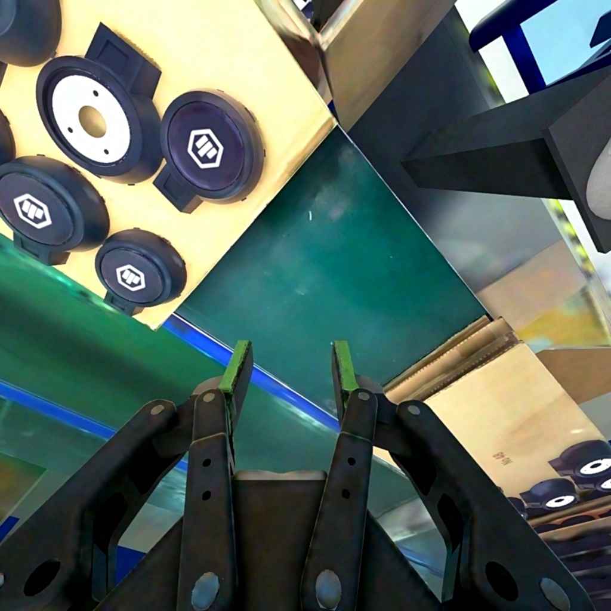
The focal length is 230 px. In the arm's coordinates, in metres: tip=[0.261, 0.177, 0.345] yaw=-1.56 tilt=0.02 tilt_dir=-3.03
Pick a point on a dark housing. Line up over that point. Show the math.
Dark housing: at (132, 80)
Where the gripper would land: (300, 245)
Offset right in the picture ≈ -0.132 m
Offset up in the picture ≈ 0.165 m
Picture right, in the arm's axes = (cos(yaw), sin(yaw)) = (cos(-1.56), sin(-1.56)) = (0.011, -1.000)
Picture up, in the arm's axes = (-sin(yaw), cos(yaw)) = (1.000, 0.011)
Move = offset right * picture right + offset up * picture up = -0.132 * (0.011, -1.000) + 0.165 * (1.000, 0.011) = (0.164, 0.134) m
Target = tip + move = (0.261, 0.177) + (0.164, 0.134) = (0.425, 0.311) m
Distance to move = sqrt(0.164^2 + 0.134^2) = 0.212 m
Lined up before the move (within 0.02 m)? 0.212 >= 0.02, so no
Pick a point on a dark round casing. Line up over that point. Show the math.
Dark round casing: at (124, 270)
Where the gripper would land: (300, 245)
Offset right in the picture ≈ -0.189 m
Offset up in the picture ≈ 0.008 m (measured in the arm's xy plane; from this camera angle, the point appears below the landing spot)
Picture right, in the arm's axes = (cos(yaw), sin(yaw)) = (cos(-1.56), sin(-1.56)) = (0.011, -1.000)
Picture up, in the arm's axes = (-sin(yaw), cos(yaw)) = (1.000, 0.011)
Move = offset right * picture right + offset up * picture up = -0.189 * (0.011, -1.000) + 0.008 * (1.000, 0.011) = (0.006, 0.189) m
Target = tip + move = (0.261, 0.177) + (0.006, 0.189) = (0.267, 0.366) m
Distance to move = sqrt(0.006^2 + 0.189^2) = 0.189 m
Lined up before the move (within 0.02 m)? 0.189 >= 0.02, so no
